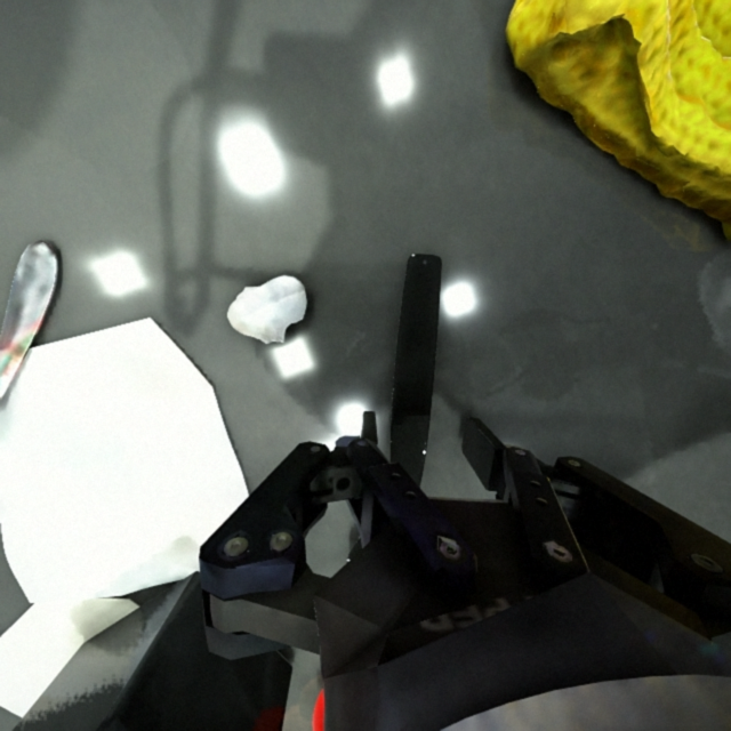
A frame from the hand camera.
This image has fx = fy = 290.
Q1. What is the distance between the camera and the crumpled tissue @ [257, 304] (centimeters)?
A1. 14.4 cm

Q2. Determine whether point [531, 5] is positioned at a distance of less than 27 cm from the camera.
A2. Yes

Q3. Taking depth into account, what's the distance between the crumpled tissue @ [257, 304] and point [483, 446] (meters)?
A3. 0.130 m

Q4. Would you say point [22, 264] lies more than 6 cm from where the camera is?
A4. Yes

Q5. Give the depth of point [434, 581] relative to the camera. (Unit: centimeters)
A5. 6.2 cm

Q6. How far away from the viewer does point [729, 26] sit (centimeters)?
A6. 12.3 cm

